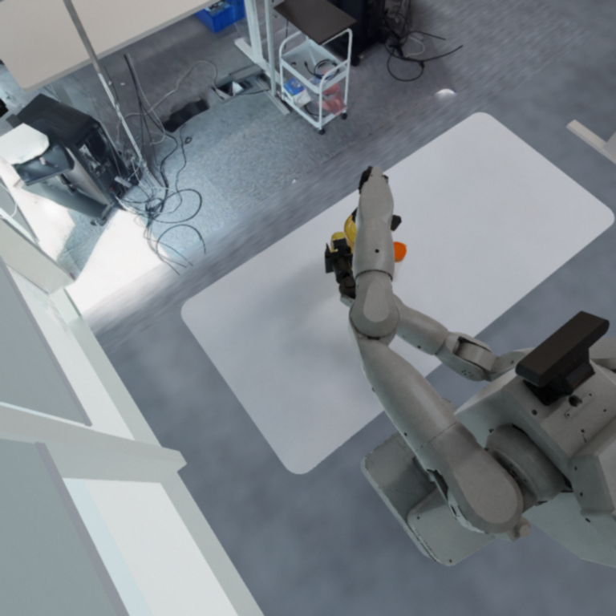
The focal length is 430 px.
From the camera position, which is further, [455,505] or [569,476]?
[455,505]

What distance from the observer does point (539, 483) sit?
787 mm

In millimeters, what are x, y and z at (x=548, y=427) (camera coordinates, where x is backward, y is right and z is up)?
(-766, 428, -212)

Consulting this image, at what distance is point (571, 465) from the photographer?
0.742 meters

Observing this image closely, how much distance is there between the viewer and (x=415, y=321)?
4.204 ft

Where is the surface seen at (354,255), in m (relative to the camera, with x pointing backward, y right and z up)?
(-1.081, 0.116, 0.132)

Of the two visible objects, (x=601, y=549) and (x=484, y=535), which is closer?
(x=601, y=549)

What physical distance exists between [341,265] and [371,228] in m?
0.311

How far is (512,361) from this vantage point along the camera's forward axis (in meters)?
1.188

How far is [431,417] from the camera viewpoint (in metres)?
0.852

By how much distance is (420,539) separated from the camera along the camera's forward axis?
171.6cm

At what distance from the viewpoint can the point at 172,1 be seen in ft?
7.612

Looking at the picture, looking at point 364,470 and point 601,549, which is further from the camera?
point 364,470

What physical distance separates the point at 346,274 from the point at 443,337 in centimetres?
35.6

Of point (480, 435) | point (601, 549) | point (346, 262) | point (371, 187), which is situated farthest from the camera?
point (346, 262)

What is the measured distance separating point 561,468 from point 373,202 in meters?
0.718

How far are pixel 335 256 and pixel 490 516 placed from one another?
0.865 meters

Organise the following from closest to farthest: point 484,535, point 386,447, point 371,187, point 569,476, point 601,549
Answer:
point 569,476 → point 601,549 → point 371,187 → point 484,535 → point 386,447

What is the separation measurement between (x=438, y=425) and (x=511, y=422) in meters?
0.138

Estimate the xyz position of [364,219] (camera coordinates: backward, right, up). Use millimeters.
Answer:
(-1102, 145, 227)

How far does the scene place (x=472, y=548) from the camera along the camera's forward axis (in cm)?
158.1

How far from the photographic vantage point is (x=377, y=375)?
0.916m

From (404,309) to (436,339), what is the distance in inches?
5.10
